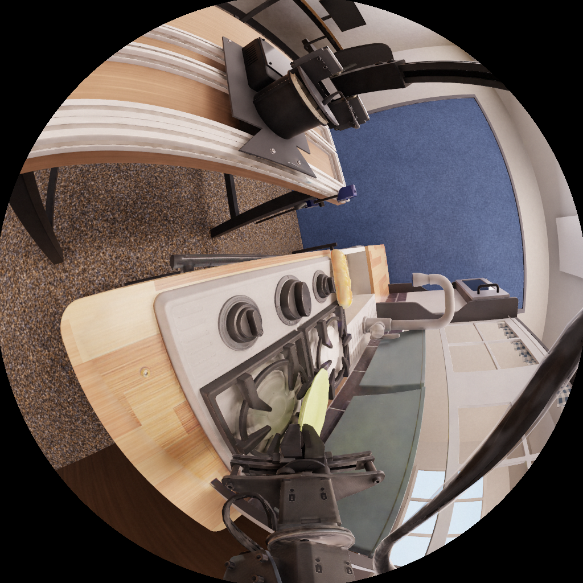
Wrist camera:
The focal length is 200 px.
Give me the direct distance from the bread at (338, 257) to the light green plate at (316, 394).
The Euclidean distance from the bread at (338, 257) to the light green plate at (316, 394) measures 0.218 m.
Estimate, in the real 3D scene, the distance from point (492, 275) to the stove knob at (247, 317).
The estimated distance from the stove knob at (247, 317) to point (492, 275) is 1.150 m.
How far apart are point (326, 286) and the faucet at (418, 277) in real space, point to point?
The real-world distance between point (326, 286) and the faucet at (418, 277) is approximately 0.301 m.
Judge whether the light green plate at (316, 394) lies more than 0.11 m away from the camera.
yes
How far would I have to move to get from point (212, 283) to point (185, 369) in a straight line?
Measured in 3D, the distance from point (212, 283) to point (185, 369) is 0.071 m.
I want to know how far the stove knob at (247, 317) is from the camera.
From where the picture was taken, the stove knob at (247, 317) is about 0.161 m away.
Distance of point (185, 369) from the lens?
Seen from the camera, point (185, 369) lies at a depth of 0.127 m.
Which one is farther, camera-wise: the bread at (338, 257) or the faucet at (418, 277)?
Of the bread at (338, 257) and the faucet at (418, 277), the one with the larger depth is the faucet.
